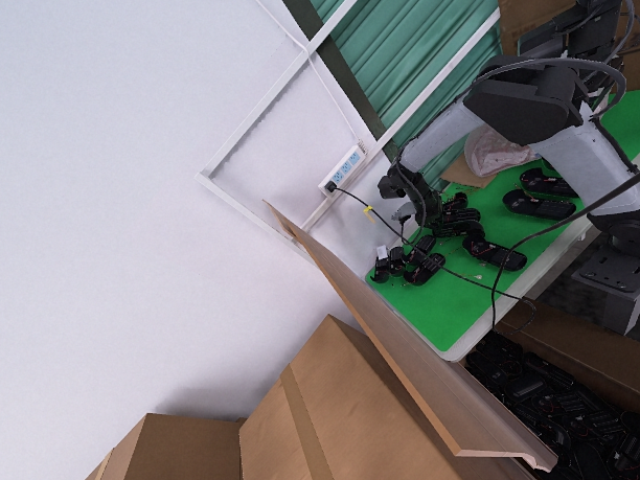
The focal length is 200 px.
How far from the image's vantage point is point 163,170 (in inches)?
19.58

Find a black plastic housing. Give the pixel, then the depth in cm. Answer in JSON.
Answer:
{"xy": [589, 458], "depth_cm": 62.2}

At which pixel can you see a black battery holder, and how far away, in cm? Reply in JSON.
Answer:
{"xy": [477, 241], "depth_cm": 59.9}

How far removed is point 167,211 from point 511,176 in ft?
3.397

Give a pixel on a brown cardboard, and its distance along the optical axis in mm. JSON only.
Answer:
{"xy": [458, 423], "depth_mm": 109}

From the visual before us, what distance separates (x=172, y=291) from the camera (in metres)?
0.613

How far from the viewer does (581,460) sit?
627 millimetres

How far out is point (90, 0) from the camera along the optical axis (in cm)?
36.6

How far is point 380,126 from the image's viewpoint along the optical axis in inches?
26.03

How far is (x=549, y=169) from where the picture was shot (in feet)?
1.903

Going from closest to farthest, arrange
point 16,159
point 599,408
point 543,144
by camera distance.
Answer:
point 543,144 < point 16,159 < point 599,408

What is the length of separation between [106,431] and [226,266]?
749 millimetres

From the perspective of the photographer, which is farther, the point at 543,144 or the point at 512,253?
the point at 512,253

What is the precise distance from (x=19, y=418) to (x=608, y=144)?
1.489 metres

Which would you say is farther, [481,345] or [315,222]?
[481,345]

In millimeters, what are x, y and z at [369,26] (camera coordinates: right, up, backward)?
(135, 592, -565)

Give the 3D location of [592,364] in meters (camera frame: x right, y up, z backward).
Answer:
(0.775, -0.356, -0.589)

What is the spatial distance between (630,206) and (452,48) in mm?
672

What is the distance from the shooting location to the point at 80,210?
0.468m

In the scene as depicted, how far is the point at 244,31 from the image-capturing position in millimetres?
457
